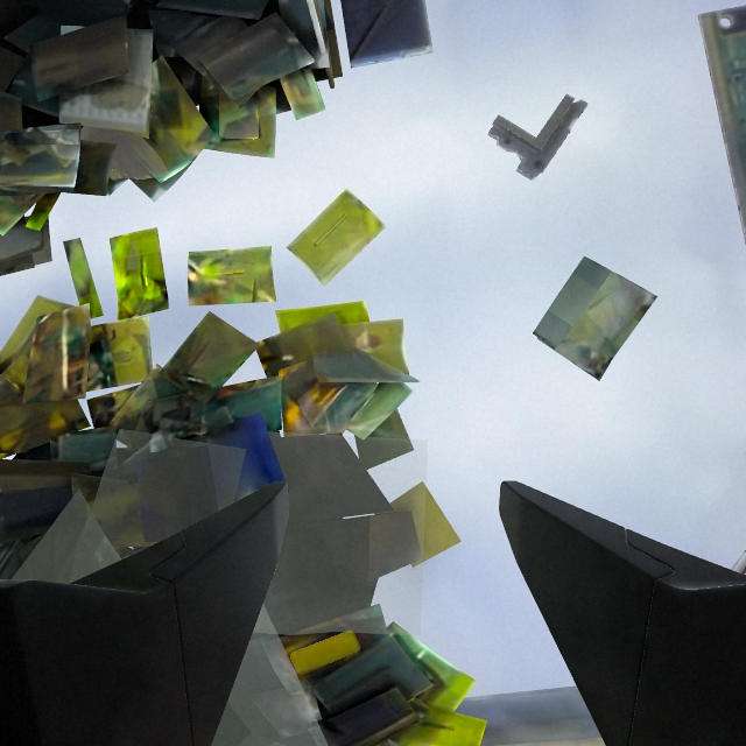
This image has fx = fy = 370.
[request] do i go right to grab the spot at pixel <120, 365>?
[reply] no
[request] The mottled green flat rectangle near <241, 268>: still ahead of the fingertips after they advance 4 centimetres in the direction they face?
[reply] yes
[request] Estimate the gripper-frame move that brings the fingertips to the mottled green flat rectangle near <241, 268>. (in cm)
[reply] left: 7.0; up: 7.2; forward: 8.9
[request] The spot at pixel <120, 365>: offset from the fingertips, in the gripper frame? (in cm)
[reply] left: 12.5; up: 2.7; forward: 7.5
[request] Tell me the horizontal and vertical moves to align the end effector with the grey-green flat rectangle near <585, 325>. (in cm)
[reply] right: 9.1; up: 4.5
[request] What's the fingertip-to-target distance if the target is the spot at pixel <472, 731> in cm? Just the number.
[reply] 13.5
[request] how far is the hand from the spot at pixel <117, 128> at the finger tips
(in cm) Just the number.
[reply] 18.7
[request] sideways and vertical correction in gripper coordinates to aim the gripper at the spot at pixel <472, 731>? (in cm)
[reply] right: 3.7; down: 12.6
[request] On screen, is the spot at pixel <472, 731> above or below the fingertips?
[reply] below
